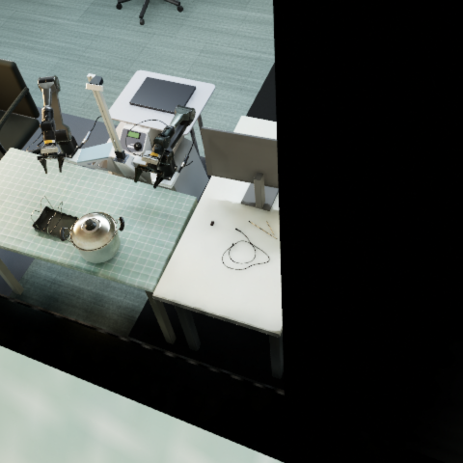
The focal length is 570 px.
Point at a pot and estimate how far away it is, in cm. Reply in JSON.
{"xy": [93, 258], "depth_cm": 269.0}
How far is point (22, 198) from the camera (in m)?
3.04
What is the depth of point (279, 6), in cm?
111.0
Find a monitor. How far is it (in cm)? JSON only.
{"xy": [251, 156], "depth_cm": 258.6}
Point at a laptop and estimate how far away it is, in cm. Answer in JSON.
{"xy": [164, 101], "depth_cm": 321.7}
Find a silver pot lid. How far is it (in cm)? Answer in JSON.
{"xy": [90, 233], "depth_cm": 263.3}
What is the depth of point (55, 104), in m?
3.00
